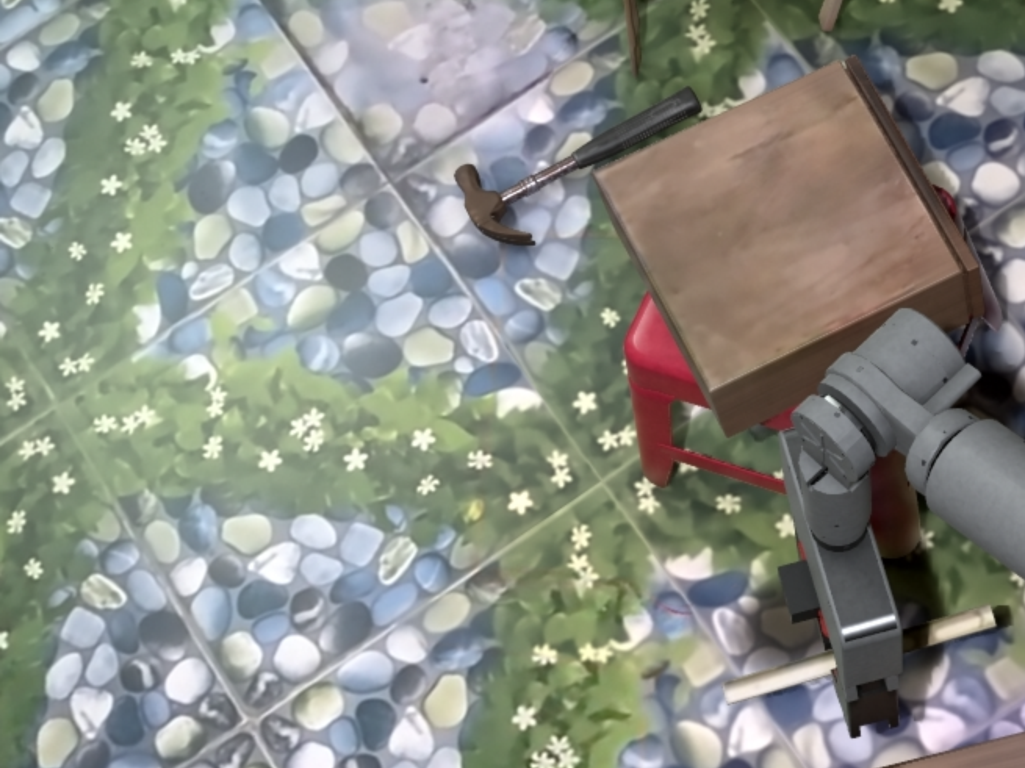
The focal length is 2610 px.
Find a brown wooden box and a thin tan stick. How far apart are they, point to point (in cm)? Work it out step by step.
Brown wooden box: pixel (791, 183), depth: about 214.5 cm
Thin tan stick: pixel (802, 670), depth: about 213.4 cm
Difference in the image plane: about 40.0 cm
Depth difference = 214.5 - 213.4 = 1.1 cm
Straight-line distance = sqrt(difference in the image plane^2 + depth difference^2) = sqrt(40.0^2 + 1.1^2) = 40.0 cm
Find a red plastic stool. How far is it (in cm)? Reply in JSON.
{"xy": [651, 380], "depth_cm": 224.8}
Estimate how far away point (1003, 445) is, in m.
1.647
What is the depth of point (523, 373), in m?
2.536
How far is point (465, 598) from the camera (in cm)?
246.5
